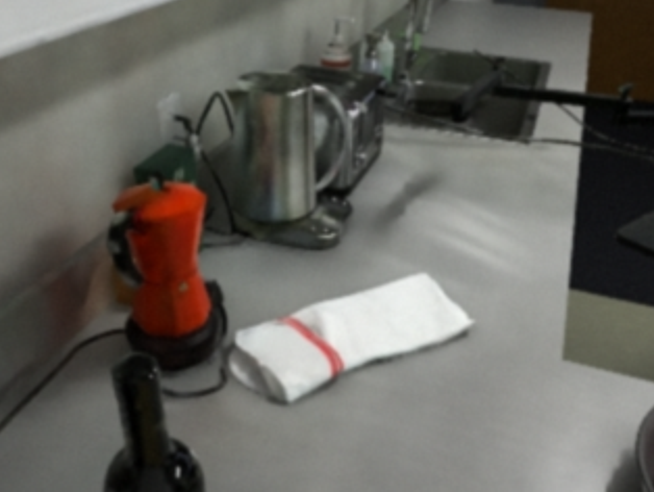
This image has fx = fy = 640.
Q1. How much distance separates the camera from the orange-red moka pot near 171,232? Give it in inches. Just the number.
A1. 29.1

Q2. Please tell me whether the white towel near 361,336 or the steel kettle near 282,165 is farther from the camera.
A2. steel kettle

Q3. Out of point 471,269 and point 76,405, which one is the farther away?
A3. point 471,269

